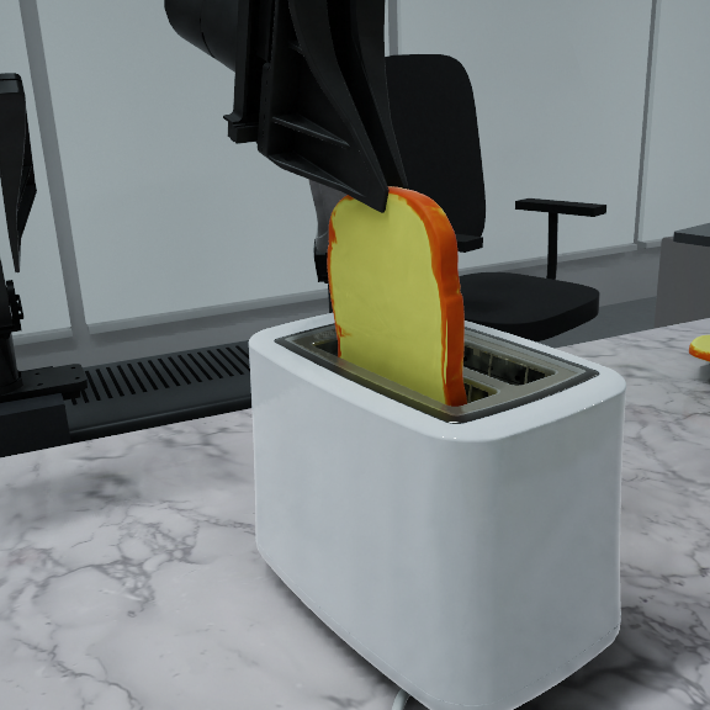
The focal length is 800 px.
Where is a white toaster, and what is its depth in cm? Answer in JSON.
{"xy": [428, 508], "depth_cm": 36.8}
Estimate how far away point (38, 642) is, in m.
0.49
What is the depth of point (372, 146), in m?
0.41
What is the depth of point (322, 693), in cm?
43.9
